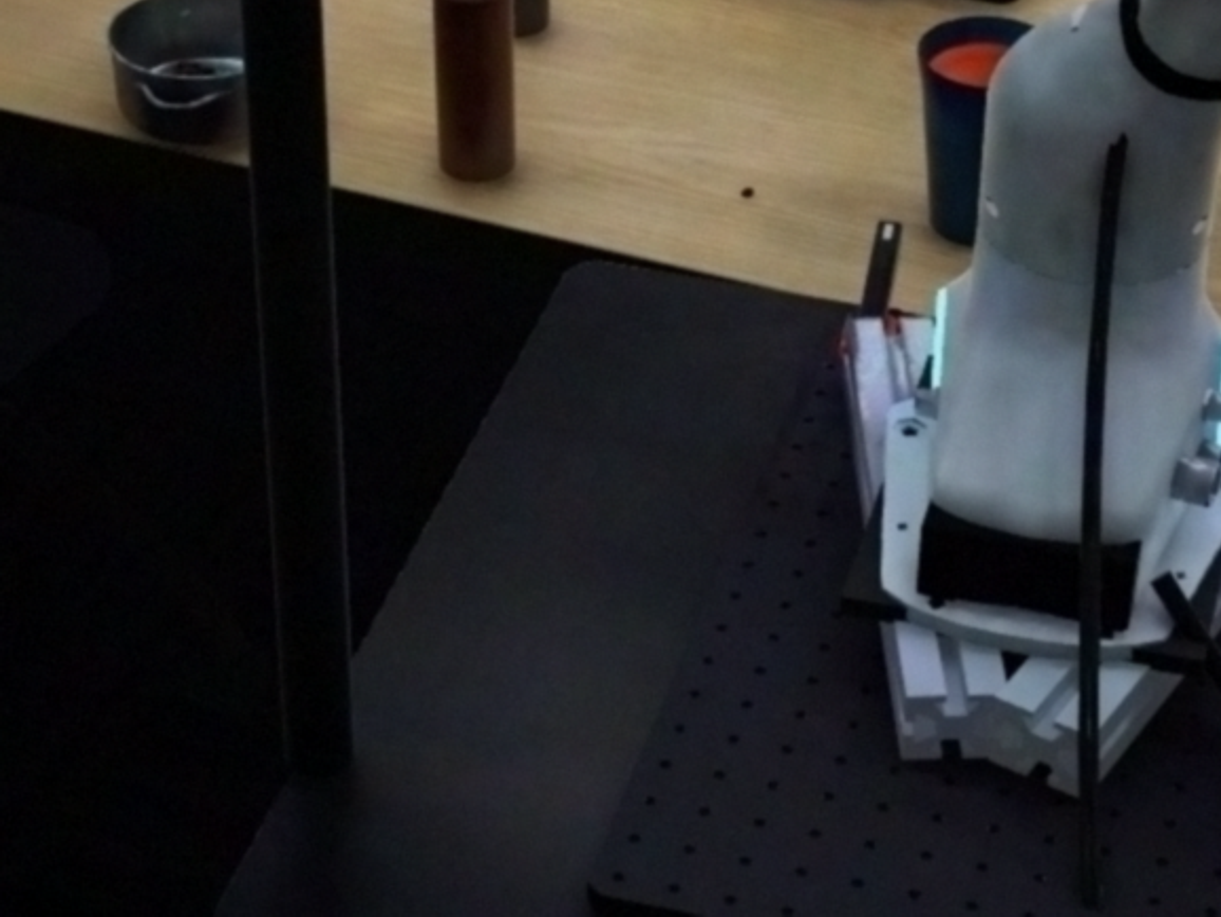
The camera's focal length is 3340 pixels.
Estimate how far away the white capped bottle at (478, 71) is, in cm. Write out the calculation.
True size ≈ 4.8 cm
Opposite edges: (435, 73), (515, 71)
Size in the image = sqrt((515 - 435)^2 + (73 - 71)^2) = 80 px
Distance = focal length * true size / size in the image = 3340 * 4.8 / 80 = 200.4 cm
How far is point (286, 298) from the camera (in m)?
1.371
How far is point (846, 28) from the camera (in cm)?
221.8
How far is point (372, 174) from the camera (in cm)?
204.6
